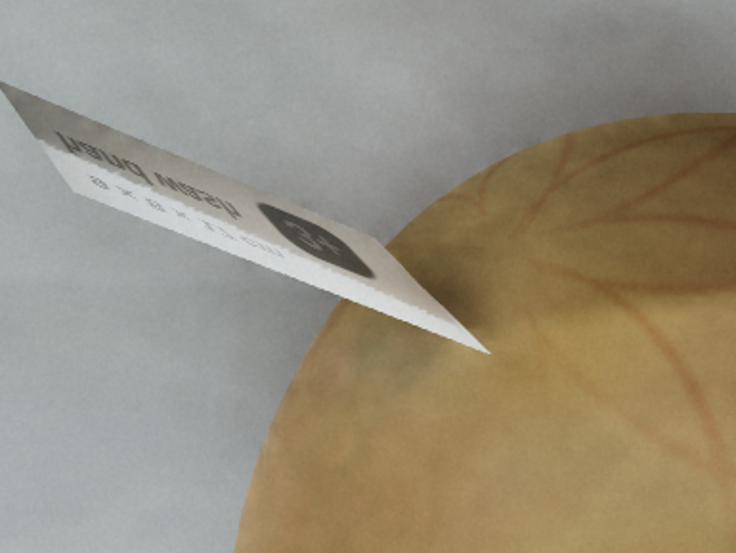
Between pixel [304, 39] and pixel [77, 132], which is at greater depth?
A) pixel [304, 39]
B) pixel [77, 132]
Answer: A
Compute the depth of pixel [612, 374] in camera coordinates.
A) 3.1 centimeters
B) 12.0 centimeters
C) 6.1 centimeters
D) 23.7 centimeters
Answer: B
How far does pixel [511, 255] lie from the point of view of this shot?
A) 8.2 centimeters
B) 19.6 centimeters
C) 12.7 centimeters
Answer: C
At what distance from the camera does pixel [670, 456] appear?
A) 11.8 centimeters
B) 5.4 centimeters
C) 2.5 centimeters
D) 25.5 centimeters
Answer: A
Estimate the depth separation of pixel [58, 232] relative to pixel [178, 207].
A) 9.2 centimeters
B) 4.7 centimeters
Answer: A
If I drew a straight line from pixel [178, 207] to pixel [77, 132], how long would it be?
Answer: 0.9 centimeters
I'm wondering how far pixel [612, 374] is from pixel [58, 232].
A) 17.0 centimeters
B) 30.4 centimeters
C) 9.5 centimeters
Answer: C
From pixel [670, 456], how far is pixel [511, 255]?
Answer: 1.9 centimeters
